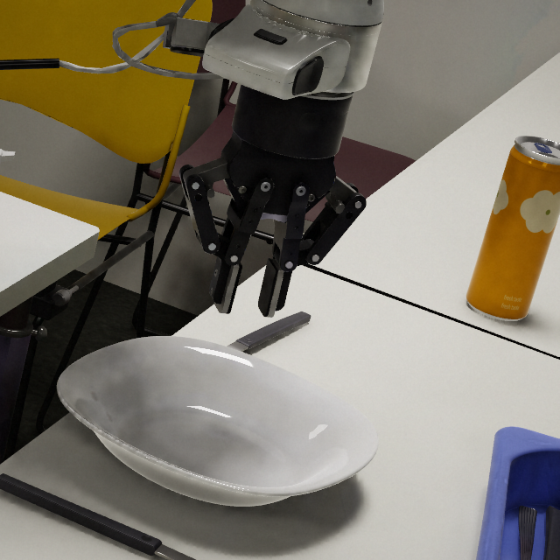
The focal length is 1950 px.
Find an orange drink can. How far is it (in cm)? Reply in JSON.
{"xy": [530, 181], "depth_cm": 168.3}
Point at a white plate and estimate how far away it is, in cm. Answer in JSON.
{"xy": [193, 401], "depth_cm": 141.6}
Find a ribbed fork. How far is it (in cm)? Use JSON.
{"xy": [527, 526], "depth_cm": 136.8}
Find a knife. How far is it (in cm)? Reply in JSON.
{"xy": [148, 544], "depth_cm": 121.6}
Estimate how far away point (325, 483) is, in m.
1.275
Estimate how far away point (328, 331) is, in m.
1.622
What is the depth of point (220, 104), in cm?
319.1
